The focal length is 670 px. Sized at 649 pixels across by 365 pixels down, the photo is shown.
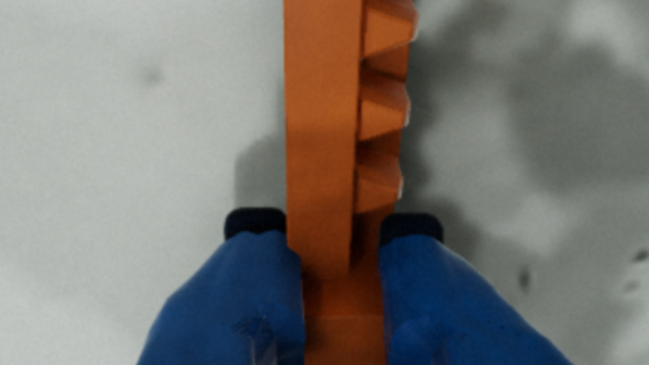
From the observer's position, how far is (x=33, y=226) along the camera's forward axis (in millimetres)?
132

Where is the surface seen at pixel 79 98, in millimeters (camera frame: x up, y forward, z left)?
(15, 118, 43)

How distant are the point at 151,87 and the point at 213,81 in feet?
0.036

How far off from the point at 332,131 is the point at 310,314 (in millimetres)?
28

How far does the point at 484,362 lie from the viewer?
3.25 inches

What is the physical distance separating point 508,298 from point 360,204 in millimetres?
62

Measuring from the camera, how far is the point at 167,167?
0.126 metres

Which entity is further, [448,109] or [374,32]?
[448,109]

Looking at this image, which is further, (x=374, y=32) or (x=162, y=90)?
(x=162, y=90)

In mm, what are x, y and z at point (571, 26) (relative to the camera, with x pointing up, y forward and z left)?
(26, 116, -41)

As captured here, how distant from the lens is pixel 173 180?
12.8 centimetres

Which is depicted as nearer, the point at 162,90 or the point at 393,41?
the point at 393,41

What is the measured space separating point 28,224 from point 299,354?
6.7 cm

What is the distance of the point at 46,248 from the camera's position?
5.31 inches

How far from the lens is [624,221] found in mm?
138

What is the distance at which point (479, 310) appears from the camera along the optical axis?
91 mm

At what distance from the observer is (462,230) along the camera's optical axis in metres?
0.137

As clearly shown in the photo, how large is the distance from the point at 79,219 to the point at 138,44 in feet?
0.129

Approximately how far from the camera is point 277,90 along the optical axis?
119 mm

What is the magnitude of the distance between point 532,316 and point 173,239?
0.265ft

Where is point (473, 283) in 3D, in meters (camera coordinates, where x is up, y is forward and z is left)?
(-0.014, 0.097, -0.021)
